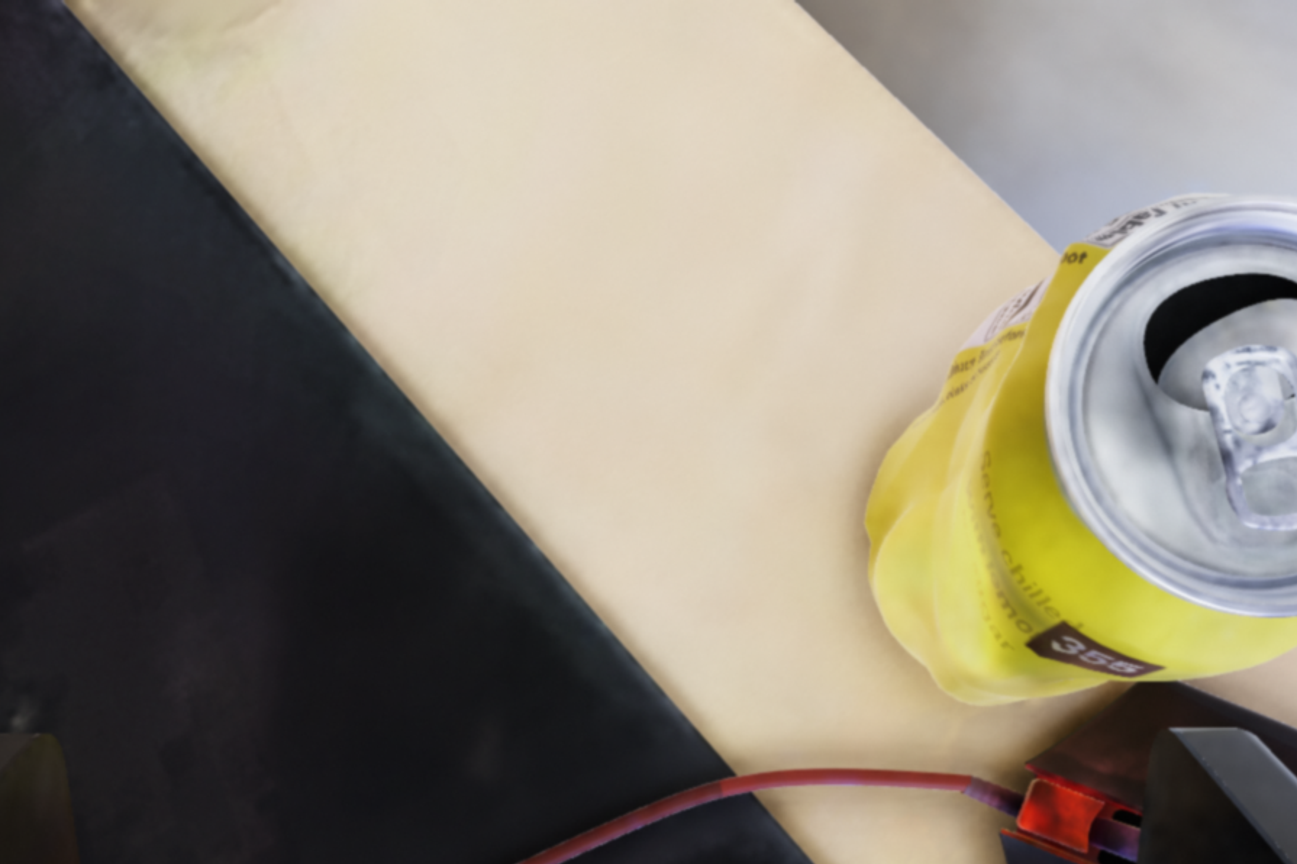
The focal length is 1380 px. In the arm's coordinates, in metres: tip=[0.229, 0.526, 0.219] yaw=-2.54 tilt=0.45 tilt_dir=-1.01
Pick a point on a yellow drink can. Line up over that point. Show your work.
Yellow drink can: pixel (1100, 499)
Where the gripper would land: (615, 752)
Offset right in the image: about 0.062 m
Offset up in the image: about 0.032 m
Image right, in the arm's axes = (cos(yaw), sin(yaw)) = (cos(-2.54), sin(-2.54)) = (-0.824, -0.566)
Image up, in the arm's axes = (-sin(yaw), cos(yaw)) = (0.566, -0.824)
Move = offset right * image right + offset up * image up = 0.062 * (-0.824, -0.566) + 0.032 * (0.566, -0.824) = (-0.033, -0.061) m
Goal = tip + move = (0.229, 0.526) + (-0.033, -0.061) = (0.196, 0.465) m
Distance to move = sqrt((-0.033)^2 + (-0.061)^2) = 0.069 m
Lined up to begin with (within 0.02 m)? 0.069 >= 0.02, so no
